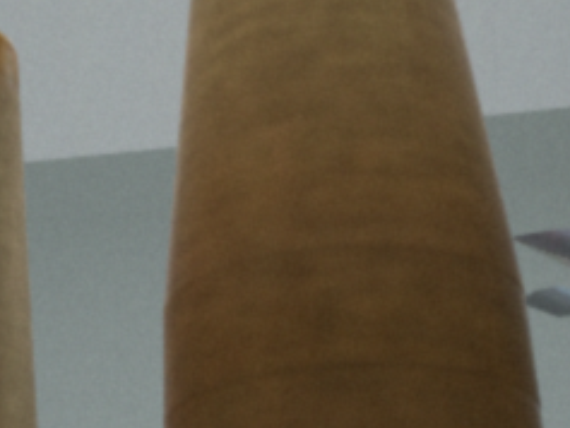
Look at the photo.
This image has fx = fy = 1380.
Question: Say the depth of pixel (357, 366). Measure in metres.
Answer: It's roughly 0.224 m from the lens.

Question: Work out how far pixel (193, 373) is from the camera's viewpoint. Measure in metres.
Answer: It's about 0.238 m away.

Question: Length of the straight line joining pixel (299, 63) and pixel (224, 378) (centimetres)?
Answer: It comes to 6.0 cm.

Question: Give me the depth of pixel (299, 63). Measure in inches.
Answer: Somewhere near 9.9 in.

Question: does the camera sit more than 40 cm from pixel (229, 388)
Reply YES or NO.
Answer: NO

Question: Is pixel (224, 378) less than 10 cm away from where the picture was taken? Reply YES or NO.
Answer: NO

